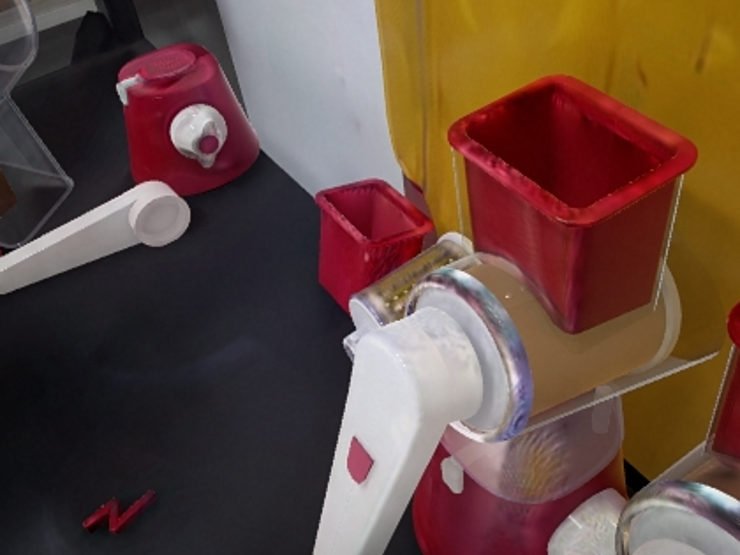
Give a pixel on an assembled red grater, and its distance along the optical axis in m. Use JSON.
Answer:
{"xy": [584, 318], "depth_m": 0.263}

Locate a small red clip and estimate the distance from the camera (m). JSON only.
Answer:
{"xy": [97, 518], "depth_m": 0.432}

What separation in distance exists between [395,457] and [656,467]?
0.608 feet

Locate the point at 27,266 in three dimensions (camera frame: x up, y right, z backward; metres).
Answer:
(0.008, -0.252, -0.578)

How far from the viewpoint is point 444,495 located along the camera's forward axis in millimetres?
360

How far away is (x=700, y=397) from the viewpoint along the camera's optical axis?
0.366 meters

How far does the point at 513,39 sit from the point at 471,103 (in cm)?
6.0

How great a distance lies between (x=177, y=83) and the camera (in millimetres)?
602

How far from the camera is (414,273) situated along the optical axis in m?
0.458

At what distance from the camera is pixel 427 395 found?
0.859 ft

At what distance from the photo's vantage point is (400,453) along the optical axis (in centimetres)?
27.5

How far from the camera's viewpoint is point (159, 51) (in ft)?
2.107

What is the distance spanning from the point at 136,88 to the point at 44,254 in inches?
5.68

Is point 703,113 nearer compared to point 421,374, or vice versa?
point 421,374

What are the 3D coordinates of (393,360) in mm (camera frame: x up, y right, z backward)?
(-28, 8, -265)

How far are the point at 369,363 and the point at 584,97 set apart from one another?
0.398 ft

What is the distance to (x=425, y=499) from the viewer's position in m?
0.384

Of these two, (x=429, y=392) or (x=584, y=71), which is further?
(x=584, y=71)

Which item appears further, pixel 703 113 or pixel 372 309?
pixel 372 309
